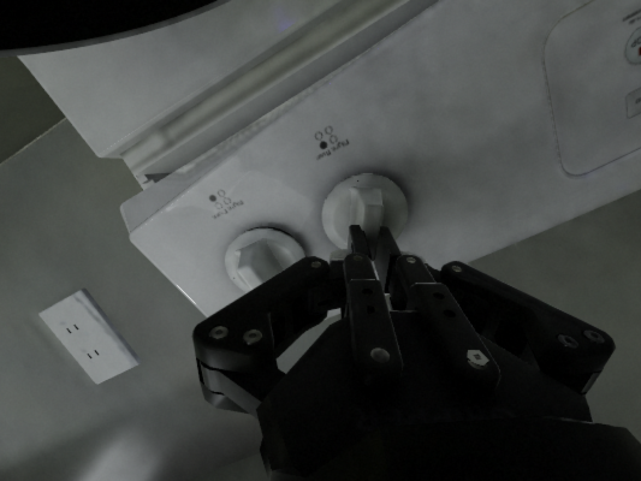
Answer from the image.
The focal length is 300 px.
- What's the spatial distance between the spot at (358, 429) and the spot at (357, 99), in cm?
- 15.1 centimetres
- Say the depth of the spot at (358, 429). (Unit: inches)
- 2.5 inches
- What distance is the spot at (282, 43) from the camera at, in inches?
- 7.0 inches
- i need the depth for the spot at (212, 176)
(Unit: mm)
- 180 millimetres
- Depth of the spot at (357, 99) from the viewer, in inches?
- 6.3 inches
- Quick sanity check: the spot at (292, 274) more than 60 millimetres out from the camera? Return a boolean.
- true
